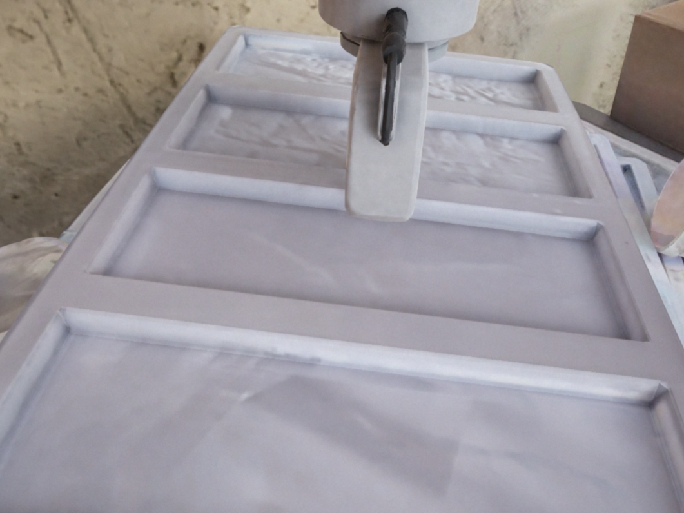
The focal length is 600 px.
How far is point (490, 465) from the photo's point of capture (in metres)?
0.269

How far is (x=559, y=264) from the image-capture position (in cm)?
37.8

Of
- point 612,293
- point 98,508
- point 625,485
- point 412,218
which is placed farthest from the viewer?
point 412,218

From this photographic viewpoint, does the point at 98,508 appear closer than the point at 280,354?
Yes

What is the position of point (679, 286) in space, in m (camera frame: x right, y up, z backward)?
(0.285, -0.025, -0.509)

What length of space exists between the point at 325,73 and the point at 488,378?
0.375m

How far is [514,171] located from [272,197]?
18.8cm

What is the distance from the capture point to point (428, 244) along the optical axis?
0.384 m

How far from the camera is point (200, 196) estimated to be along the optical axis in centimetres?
40.6

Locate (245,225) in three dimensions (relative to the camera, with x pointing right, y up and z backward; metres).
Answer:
(-0.062, 0.020, -0.385)

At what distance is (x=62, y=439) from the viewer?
265mm

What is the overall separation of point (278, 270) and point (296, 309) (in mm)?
48

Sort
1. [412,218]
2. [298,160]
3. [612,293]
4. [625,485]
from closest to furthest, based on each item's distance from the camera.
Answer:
[625,485]
[612,293]
[412,218]
[298,160]

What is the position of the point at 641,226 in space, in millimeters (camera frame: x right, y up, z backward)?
(276, 28, -554)

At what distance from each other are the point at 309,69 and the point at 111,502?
44.0cm

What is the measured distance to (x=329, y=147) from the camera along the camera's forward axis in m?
0.467

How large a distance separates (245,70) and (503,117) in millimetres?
241

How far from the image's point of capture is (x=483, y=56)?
2.017 feet

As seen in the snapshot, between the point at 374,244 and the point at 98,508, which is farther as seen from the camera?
the point at 374,244

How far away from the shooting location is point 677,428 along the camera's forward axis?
27.8cm

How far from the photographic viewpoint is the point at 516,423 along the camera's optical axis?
0.286m

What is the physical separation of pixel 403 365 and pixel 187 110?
280mm

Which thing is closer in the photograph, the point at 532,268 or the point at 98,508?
the point at 98,508
